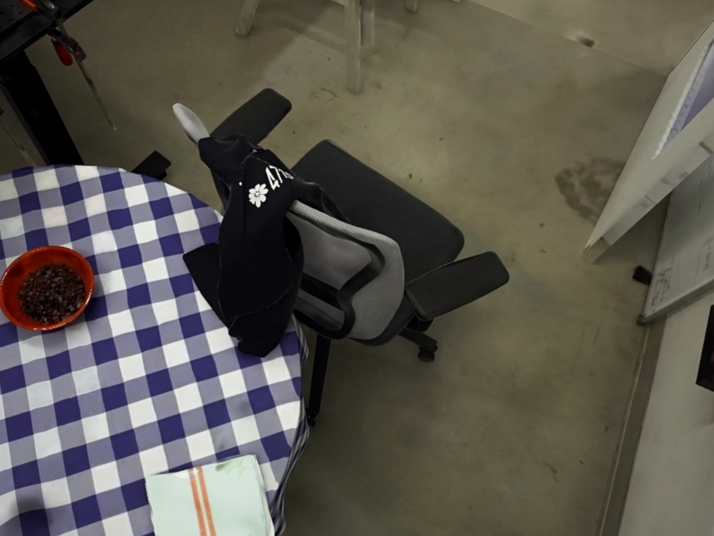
**How much is the distance from the red bowl at (30, 261) to the office chair at (385, 272)? (in centimetres) Number only.**
65.4

**Guess how far the dark brown chunks at (67, 300) is from the lens. (in centimetres) Number only.**
115.0

**which is deeper the wooden chair at (366, 30) or the office chair at (385, 272)**
wooden chair

**How much farther into the scene does pixel (443, 485) lie than pixel (275, 426)? (in centimetres) Number only.**
70.8

**how far away is the black garment at (256, 296) from the camera in this shot
(in centimetres) Number only.**
102.5

**What's the depth of the red bowl at (30, 261) in this frame? (in centimetres) Number only.**
115.3

